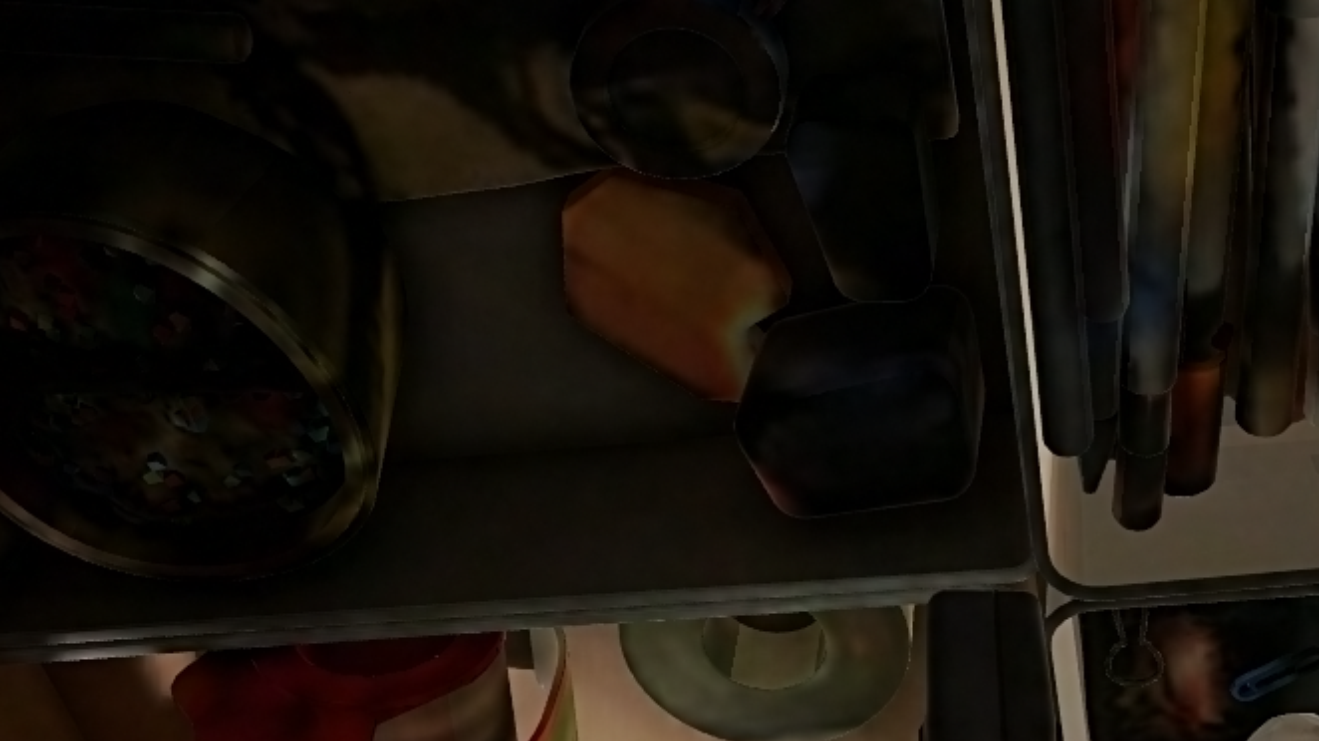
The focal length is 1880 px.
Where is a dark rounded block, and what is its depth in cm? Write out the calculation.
Location: (839, 371)
Endpoints: (844, 305), (873, 509)
Apparent size = sqrt((873 - 844)^2 + (509 - 305)^2) = 206 px
Physical size: about 3.9 cm
Depth = focal length * physical size / apparent size = 1880 * 3.9 / 206 = 35.6 cm
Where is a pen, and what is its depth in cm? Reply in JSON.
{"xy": [1088, 96], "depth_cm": 27.3}
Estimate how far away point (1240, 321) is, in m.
0.32
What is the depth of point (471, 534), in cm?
35.7
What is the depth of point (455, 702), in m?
0.35
